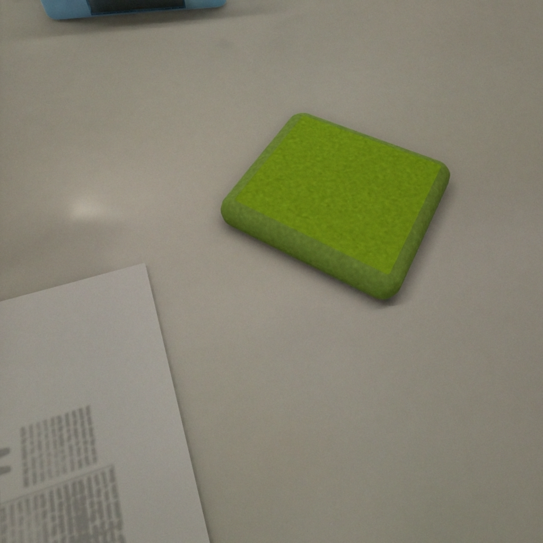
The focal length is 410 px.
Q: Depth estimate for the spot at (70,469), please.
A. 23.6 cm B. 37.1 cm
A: A.
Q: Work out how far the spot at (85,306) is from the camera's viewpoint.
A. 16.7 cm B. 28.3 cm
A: B.
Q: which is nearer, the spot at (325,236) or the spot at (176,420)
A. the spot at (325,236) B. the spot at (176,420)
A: B.
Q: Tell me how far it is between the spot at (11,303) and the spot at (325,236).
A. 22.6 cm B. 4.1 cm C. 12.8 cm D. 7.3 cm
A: A.
